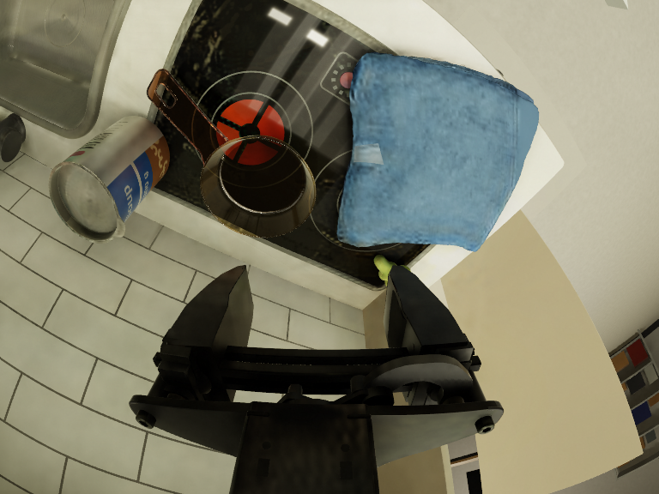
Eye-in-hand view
Operator: What's the straight distance from the blue towel at pixel column 408, row 110 over to the pan at pixel column 243, row 199?
A) 8.3 inches
B) 5.7 inches
Robot: B) 5.7 inches
Operator: Estimate depth: the spot at pixel column 344, row 299.
A) 13.2 inches
B) 19.8 inches
Robot: A) 13.2 inches
Operator: Quick one: how much further out is the pan at pixel column 243, row 199 than the spot at pixel column 204, row 337?
A) 43.3 inches
B) 22.8 inches
C) 6.4 inches
D) 12.0 inches
Robot: C) 6.4 inches
Operator: What's the front-to-back distance from the spot at pixel column 200, row 335 to the spot at pixel column 144, row 157, relative to the camera?
A) 13.8 inches
B) 7.2 inches
C) 3.8 inches
D) 26.5 inches
Robot: C) 3.8 inches
Operator: How do the blue towel at pixel column 408, row 110 and the spot at pixel column 591, row 142 compare, which is closer to the camera?
A) the spot at pixel column 591, row 142
B) the blue towel at pixel column 408, row 110
Robot: B) the blue towel at pixel column 408, row 110
Operator: Find the real distance, not the image one, between the spot at pixel column 591, row 142 and the spot at pixel column 365, row 15.
A) 29.0 inches
B) 50.8 inches
Robot: B) 50.8 inches
Operator: Is the spot at pixel column 365, row 15 nearer than 10 inches to the camera or not?
A) Yes
B) No
Robot: A) Yes
